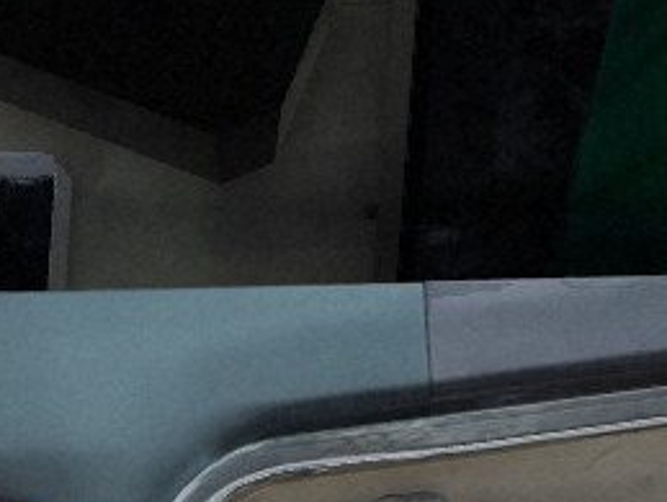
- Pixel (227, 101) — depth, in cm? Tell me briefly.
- It's roughly 70.9 cm from the lens.
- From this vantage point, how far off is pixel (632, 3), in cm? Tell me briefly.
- It's 72.6 cm away.
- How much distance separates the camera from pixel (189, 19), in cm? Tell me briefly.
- 72.0 cm or so.
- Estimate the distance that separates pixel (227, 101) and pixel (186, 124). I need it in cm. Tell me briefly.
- I get 5.5 cm.
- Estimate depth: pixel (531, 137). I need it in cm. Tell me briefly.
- Approximately 76.1 cm.
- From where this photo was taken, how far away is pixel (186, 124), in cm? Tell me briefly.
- Pixel (186, 124) sits about 69.9 cm away.
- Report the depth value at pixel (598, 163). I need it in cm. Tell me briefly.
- Roughly 68.6 cm.
